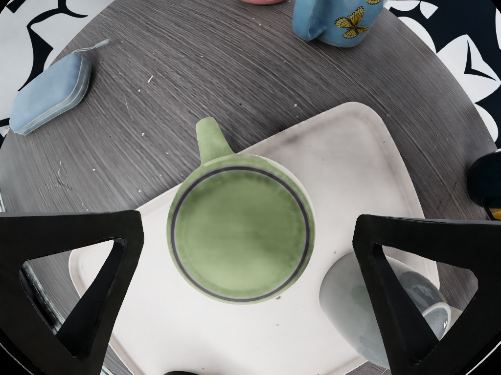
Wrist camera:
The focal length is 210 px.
Side of pixel (201,11) with respect to the end effector: left or right? -> Left.
How far away is the light blue pencil case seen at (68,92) from the hand's fingertips, in centimeters? -> 26.7 cm.
Could you tell me how far to the left or right pixel (286,96) is from the fingers, in centimeters? -> Right by 3.6 cm.
wrist cam: pixel (346,297) above or below the jaws' center line, how far
Measure in centimeters. -> Down by 7.3 cm.
